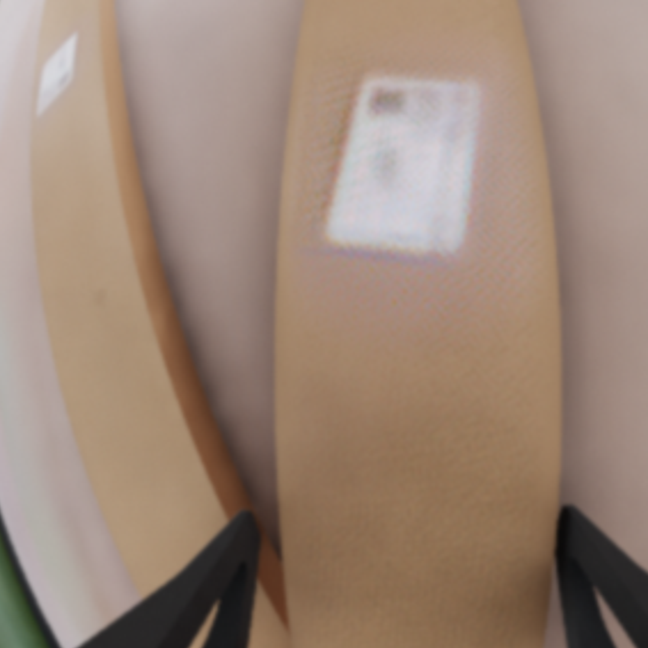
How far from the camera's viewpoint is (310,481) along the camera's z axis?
0.399 ft

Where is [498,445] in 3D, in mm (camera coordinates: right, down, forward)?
(45, 32, 105)

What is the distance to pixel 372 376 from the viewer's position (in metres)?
0.119

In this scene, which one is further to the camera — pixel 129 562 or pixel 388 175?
pixel 129 562

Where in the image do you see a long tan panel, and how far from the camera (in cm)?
(394, 280), 12.0 cm

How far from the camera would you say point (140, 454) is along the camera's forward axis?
0.170 meters

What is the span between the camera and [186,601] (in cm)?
7.6

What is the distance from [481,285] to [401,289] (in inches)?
0.86

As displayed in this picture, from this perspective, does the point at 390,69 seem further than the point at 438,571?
Yes

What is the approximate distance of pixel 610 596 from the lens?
67mm

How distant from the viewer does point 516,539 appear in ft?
0.325

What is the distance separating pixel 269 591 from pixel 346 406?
86mm

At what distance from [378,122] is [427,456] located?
0.101 m

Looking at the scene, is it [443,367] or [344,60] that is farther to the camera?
[344,60]

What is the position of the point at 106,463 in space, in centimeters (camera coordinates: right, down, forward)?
(-10.3, 6.1, 17.9)

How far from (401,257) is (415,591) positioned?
0.315ft

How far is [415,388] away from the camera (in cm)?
11.4

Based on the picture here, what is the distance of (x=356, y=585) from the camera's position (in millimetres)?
113
